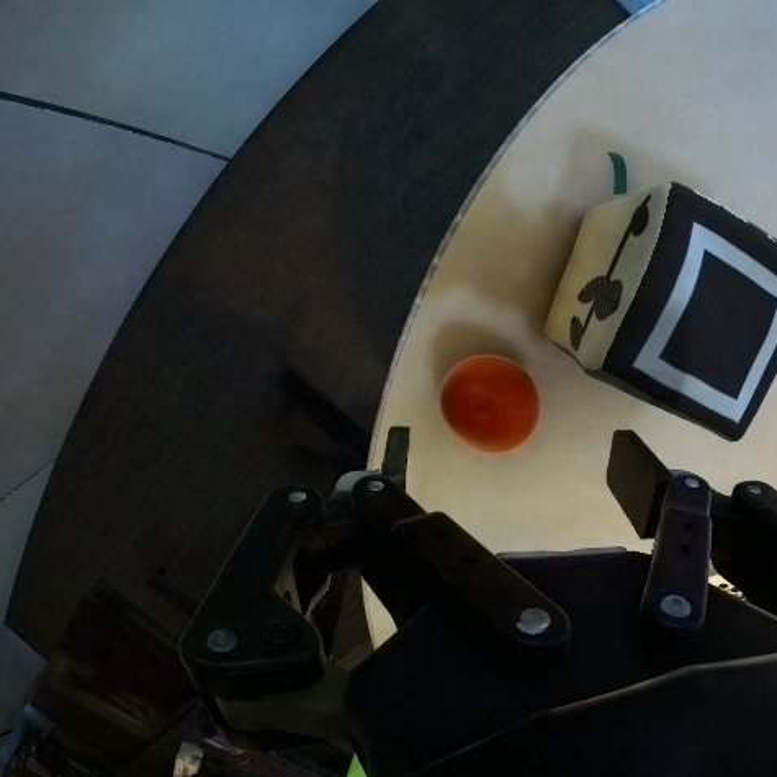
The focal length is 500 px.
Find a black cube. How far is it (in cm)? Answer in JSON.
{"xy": [646, 291], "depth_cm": 15.2}
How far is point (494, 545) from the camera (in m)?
0.281
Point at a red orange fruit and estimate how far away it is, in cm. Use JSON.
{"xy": [493, 408], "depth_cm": 19.9}
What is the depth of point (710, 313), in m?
0.156
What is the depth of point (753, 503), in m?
0.111
